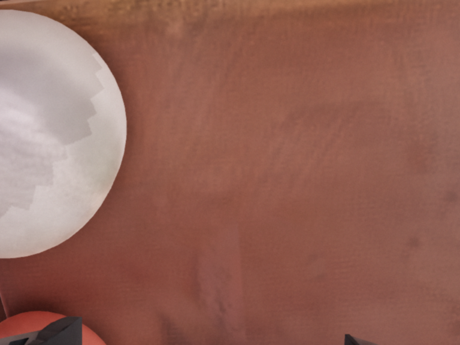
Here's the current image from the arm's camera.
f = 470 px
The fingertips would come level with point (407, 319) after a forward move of 0.10 meters.
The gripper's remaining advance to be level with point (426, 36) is 0.07 meters.
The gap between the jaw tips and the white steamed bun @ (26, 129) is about 0.08 meters.
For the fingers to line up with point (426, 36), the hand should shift 0.08 meters to the right.
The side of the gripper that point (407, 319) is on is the right.
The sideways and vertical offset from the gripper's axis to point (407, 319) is 0.09 meters to the right and 0.03 meters down.
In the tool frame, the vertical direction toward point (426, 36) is up.
